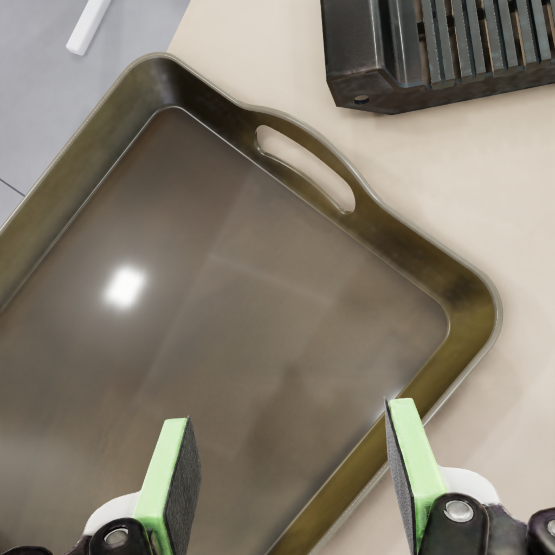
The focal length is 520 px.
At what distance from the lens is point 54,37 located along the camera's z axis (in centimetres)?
166.0

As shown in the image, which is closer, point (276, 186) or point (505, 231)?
point (505, 231)

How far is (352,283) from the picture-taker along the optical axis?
0.983 ft

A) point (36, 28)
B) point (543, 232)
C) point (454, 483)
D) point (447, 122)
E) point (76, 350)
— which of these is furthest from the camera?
point (36, 28)

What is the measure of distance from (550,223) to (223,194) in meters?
0.191

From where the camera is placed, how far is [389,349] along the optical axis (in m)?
0.286

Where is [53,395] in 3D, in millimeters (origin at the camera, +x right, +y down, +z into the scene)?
(-149, 79, 347)

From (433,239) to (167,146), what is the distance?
0.635ft

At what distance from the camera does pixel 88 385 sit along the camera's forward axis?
340 mm

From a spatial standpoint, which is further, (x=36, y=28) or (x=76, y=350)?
(x=36, y=28)

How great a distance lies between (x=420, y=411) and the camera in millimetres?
256

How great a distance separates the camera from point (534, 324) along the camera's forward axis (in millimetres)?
270

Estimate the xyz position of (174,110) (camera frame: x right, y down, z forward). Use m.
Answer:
(-0.071, -0.115, 0.361)

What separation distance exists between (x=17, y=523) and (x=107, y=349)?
4.93 inches

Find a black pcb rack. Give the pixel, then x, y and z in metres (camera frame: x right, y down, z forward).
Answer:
[361,33], at (0.044, -0.128, 0.274)

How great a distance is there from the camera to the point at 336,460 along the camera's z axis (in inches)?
11.15

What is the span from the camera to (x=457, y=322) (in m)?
0.274

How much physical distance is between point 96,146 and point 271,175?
127 mm
